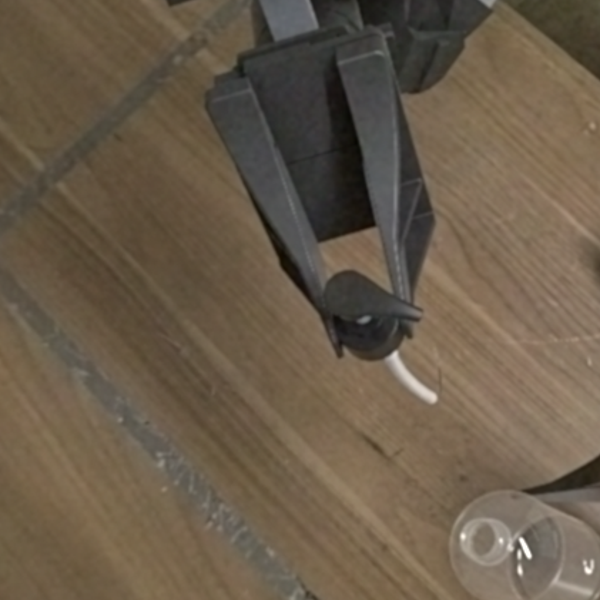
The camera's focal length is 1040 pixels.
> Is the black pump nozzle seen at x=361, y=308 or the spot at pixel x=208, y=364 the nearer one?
black pump nozzle seen at x=361, y=308
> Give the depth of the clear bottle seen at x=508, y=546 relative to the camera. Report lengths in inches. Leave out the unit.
23.1
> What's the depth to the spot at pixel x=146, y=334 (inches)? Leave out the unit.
34.7
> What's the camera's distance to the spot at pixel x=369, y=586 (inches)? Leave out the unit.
30.3
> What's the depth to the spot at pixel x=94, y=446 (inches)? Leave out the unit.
33.8
